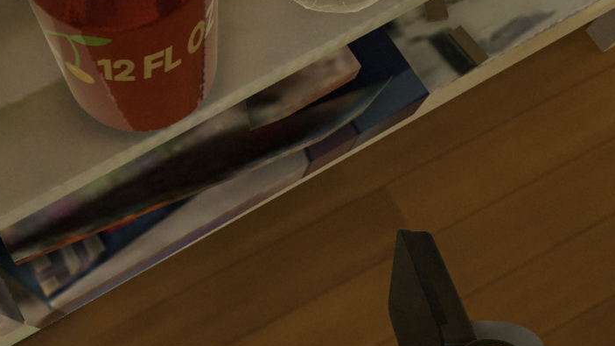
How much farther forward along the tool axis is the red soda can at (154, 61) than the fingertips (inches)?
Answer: 3.9 inches
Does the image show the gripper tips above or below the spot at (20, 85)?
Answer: below
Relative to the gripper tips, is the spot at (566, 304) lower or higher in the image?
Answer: lower
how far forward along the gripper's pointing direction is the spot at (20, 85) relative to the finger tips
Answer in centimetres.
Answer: 17.3 centimetres
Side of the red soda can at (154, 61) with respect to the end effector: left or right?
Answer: left
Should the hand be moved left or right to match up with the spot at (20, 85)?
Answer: left
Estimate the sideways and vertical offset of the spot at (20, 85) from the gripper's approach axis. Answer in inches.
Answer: left: 3.1 inches, down: 1.4 inches
